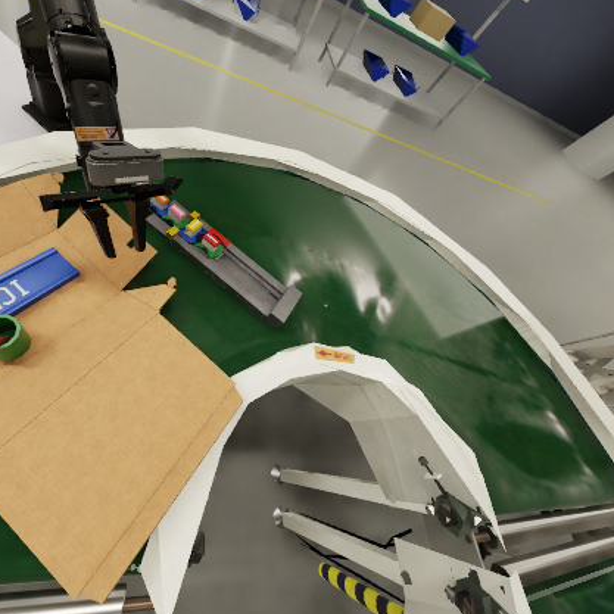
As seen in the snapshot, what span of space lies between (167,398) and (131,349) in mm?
83

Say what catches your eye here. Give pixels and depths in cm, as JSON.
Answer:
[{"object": "long grey track", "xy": [268, 295], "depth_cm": 58.0}, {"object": "teacup", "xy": [19, 333], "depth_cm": 29.0}, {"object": "cardboard box", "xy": [97, 440], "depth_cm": 30.8}]

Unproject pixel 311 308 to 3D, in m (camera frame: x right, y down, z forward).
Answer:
(-0.010, -0.007, 0.635)

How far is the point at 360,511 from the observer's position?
4.626 feet

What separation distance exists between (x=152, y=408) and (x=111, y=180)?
28.4 cm

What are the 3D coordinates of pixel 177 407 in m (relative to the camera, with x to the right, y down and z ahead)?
(-0.182, 0.128, 0.367)

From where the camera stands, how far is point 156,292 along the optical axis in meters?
0.42

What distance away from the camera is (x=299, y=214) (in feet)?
2.43

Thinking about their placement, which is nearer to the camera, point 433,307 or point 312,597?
point 433,307

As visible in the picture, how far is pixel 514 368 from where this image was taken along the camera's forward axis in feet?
3.05

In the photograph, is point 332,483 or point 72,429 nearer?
point 72,429

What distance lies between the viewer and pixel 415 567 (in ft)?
2.34

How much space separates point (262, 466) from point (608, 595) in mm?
899

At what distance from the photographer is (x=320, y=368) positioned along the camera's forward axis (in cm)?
54.6

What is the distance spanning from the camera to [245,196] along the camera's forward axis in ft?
2.17

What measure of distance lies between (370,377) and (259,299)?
0.837 feet

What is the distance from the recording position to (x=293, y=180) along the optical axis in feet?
2.59

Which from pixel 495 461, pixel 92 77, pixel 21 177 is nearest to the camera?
pixel 92 77
